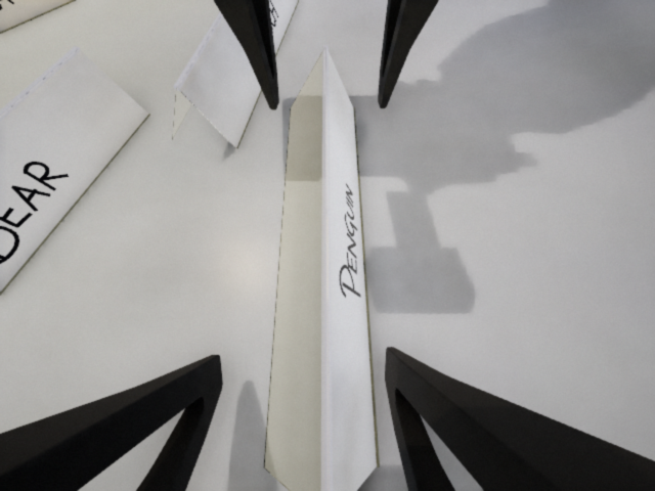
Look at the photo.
TCP aim correction toward the spot at pixel (497, 274) ... Right by 10 cm and up by 2 cm.
TCP aim correction toward the spot at pixel (367, 56) ... Right by 4 cm and up by 17 cm.
gap fingertips the spot at pixel (11, 217) ... 17 cm.
the spot at pixel (367, 56) forward distance from tips along the approach axis ... 15 cm.
